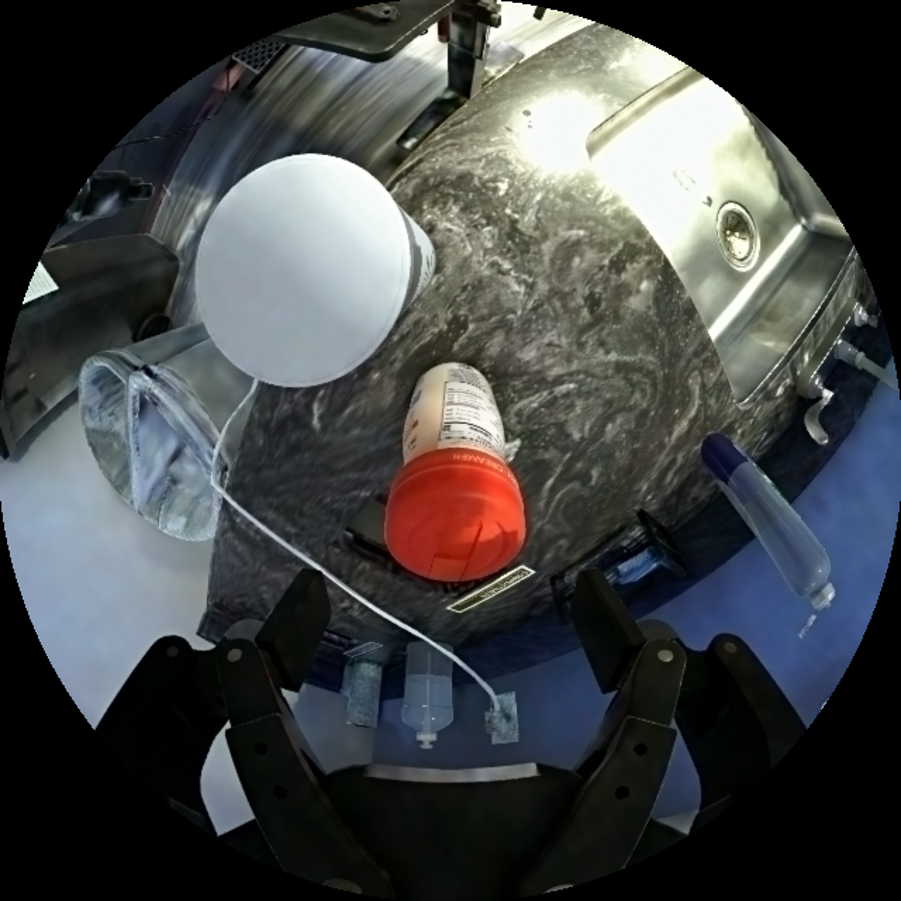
**Question:** How far do I need to slide sideways to line up with the dish soap bottle at x=783, y=521?
**Answer:** Right 34.0 cm.

**Question:** How far do I need to slide sideways to line up with the creamer bottle at x=459, y=389?
**Answer:** Right 0.6 cm.

**Question:** How far do I need to slide sideways to line up with the spot at x=466, y=352?
**Answer:** Right 1.4 cm.

**Question:** How far do I need to slide sideways to line up with the spot at x=666, y=404?
**Answer:** Right 24.3 cm.

**Question:** How far do I need to slide sideways to line up with the spot at x=617, y=241?
**Answer:** Right 14.4 cm.

**Question:** Given the gripper's current pointing direction, how far ahead of the fingertips is the dish soap bottle at x=783, y=521?
**Answer:** 6.6 cm.

**Question:** How far does the creamer bottle at x=459, y=389 lie from the point of view of this shot?
**Answer:** 21.2 cm.

**Question:** how far till the fingertips are even with the spot at x=666, y=404
**Answer:** 20.1 cm.

